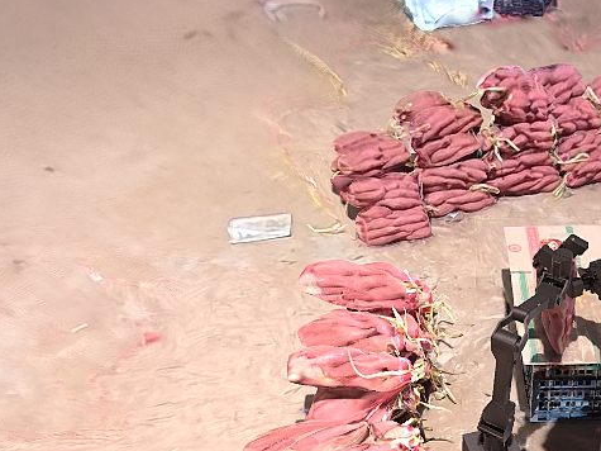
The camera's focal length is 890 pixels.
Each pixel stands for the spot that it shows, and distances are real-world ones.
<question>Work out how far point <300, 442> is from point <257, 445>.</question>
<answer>approx. 0.18 m</answer>
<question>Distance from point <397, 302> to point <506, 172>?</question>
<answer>approx. 1.48 m</answer>
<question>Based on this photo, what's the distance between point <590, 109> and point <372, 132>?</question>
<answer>approx. 1.06 m</answer>
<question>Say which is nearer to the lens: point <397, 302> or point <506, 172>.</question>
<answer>point <397, 302></answer>
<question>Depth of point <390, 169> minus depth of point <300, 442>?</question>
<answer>approx. 1.55 m</answer>
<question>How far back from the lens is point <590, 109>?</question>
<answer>approx. 4.23 m</answer>
